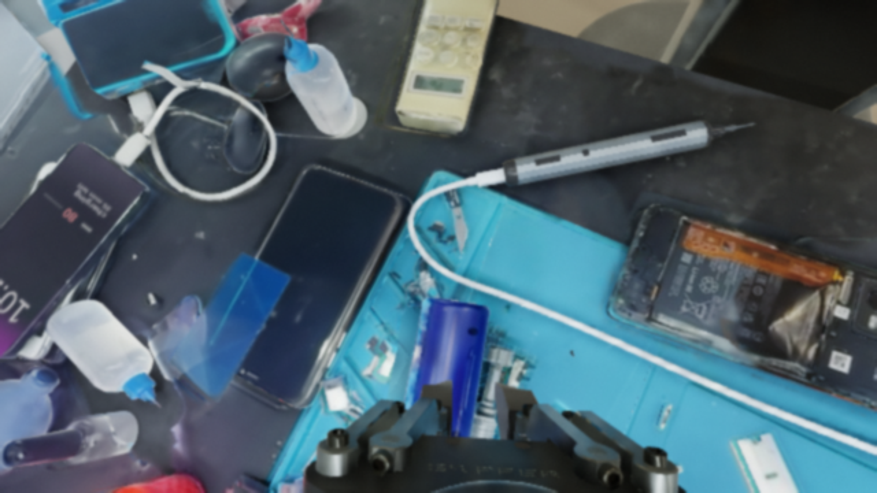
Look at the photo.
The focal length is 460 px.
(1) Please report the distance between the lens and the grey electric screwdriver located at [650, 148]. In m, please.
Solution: 0.284
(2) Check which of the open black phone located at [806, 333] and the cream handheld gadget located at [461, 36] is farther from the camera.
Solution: cream handheld gadget
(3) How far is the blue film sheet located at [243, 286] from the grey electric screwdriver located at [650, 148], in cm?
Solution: 27.6
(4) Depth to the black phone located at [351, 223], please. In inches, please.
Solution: 12.0
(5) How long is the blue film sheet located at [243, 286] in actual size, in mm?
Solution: 87
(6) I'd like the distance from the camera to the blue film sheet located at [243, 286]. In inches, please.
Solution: 11.9
